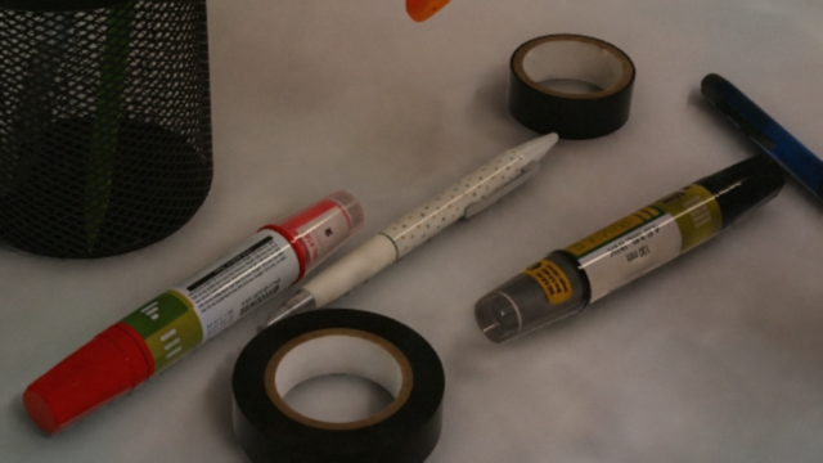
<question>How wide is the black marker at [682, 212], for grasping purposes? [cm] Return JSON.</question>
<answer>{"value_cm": 1.9}</answer>
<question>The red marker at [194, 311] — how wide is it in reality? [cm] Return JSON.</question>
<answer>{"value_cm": 2.0}</answer>
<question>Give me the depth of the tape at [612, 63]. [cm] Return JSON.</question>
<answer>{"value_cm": 61.4}</answer>
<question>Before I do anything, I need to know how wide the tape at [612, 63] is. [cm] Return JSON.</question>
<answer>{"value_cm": 4.6}</answer>
